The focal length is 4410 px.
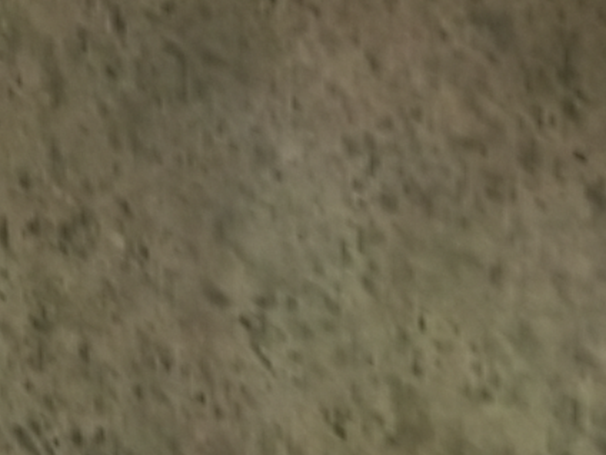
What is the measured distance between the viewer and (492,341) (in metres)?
0.76

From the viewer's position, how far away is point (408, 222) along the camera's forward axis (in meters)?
0.77

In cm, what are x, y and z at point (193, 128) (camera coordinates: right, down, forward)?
(-2.0, -1.8, 80.9)

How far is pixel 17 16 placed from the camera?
84.4cm

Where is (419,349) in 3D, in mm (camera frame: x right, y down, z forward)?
(20, 21, 773)

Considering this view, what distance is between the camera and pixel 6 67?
852 mm

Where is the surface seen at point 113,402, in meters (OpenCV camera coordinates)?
(-0.037, 0.034, 0.854)

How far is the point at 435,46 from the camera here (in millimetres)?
747

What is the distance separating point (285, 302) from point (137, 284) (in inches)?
1.79

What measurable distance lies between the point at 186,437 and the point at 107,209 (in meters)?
0.05

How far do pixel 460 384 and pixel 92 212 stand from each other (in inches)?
4.17

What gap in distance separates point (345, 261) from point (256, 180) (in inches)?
1.02

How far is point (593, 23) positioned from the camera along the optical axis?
2.342 feet

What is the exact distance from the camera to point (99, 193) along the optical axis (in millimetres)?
839

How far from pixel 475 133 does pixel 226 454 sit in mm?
111

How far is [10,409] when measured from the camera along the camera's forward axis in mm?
885

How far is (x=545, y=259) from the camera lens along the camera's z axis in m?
0.74
